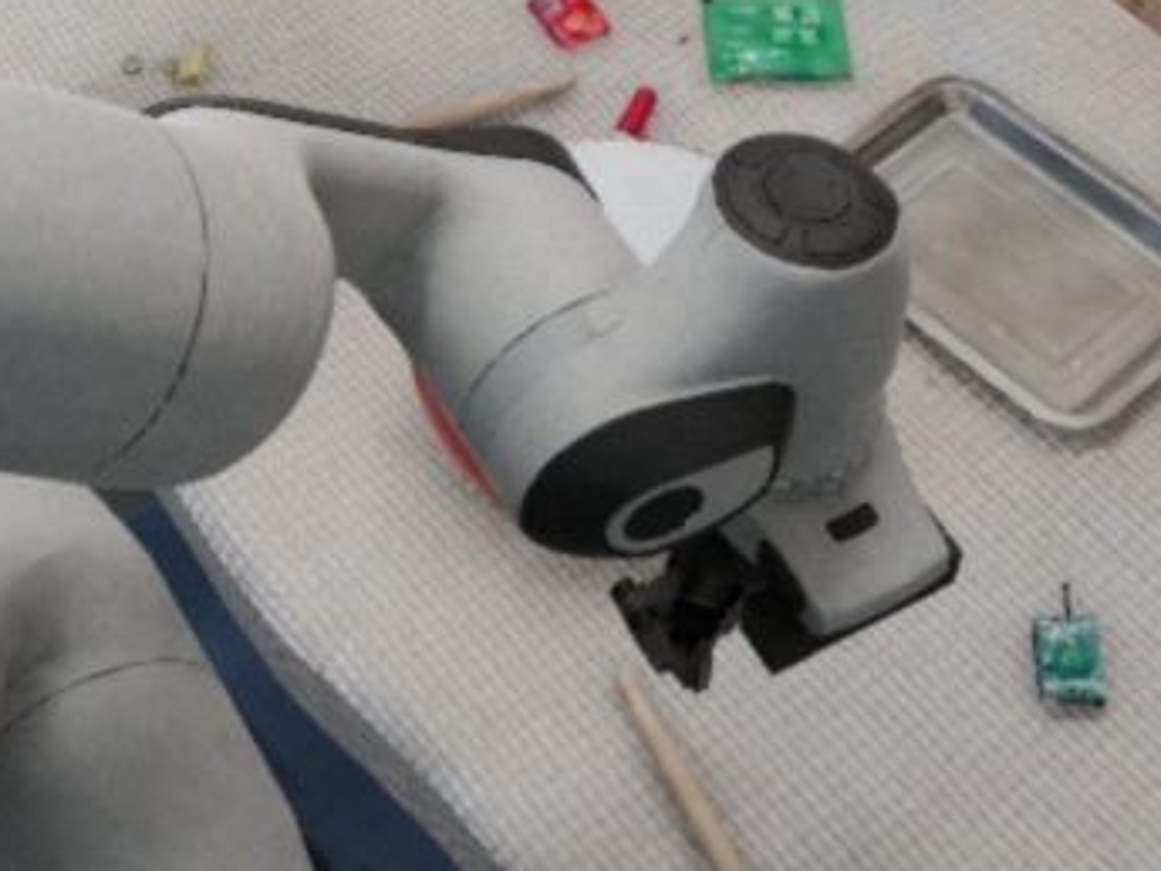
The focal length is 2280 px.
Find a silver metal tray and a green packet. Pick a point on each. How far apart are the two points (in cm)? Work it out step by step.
Silver metal tray: at (1051, 305), depth ≈ 143.1 cm
Green packet: at (801, 21), depth ≈ 158.8 cm
Difference in the image plane ≈ 23.4 cm
Depth difference = 158.8 − 143.1 = 15.7 cm
Straight-line distance = √(difference in the image plane² + depth difference²) = √(23.4² + 15.7²) = 28.2 cm
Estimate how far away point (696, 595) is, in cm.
100.1
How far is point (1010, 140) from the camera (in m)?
1.511
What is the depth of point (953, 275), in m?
1.448
